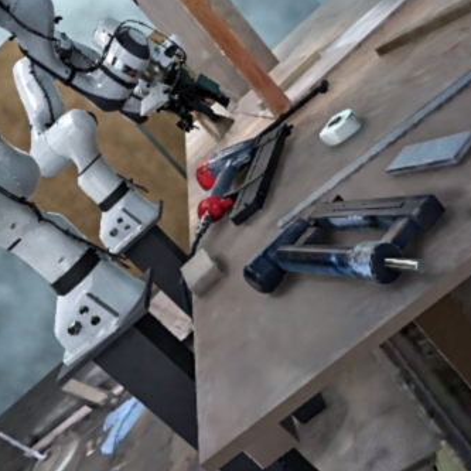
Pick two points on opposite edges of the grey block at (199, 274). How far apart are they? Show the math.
Physical size ≈ 5.7 cm
Edges: (188, 285), (214, 261)
Size in the image = √((214 - 188)² + (285 - 261)²) = 35 px
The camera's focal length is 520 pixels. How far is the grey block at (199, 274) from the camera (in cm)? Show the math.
Distance = focal length × physical size / size in the image = 520 × 5.7 / 35 = 84.7 cm
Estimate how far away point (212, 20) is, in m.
1.279
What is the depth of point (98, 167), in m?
1.534
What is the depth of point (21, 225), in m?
0.932
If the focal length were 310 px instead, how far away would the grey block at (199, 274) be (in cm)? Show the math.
Distance = focal length × physical size / size in the image = 310 × 5.7 / 35 = 50.5 cm
